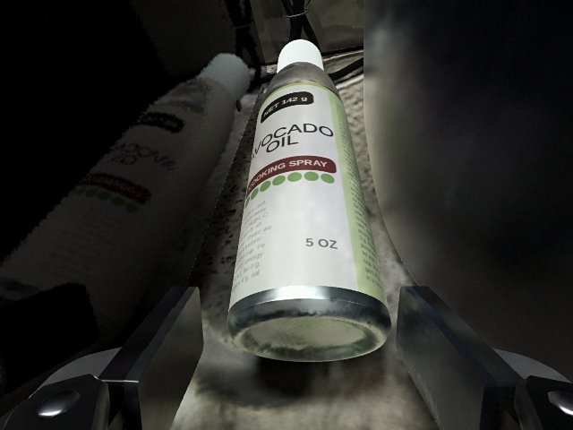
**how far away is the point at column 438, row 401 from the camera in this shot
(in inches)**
The z-distance from the camera to the point at column 438, row 401 is 2.5 inches.

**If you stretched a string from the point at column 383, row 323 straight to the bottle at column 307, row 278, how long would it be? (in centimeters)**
The segment joining the point at column 383, row 323 and the bottle at column 307, row 278 has a length of 2.6 centimeters.

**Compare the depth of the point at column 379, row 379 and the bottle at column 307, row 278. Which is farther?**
When the point at column 379, row 379 and the bottle at column 307, row 278 are compared by camera distance, the farther is the point at column 379, row 379.

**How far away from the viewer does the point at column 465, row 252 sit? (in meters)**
In this image, the depth of the point at column 465, row 252 is roughly 0.078 meters.

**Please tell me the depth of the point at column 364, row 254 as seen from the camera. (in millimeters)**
Along the camera's viewing axis, the point at column 364, row 254 is 88 millimeters out.

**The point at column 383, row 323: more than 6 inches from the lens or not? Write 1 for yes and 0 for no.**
0

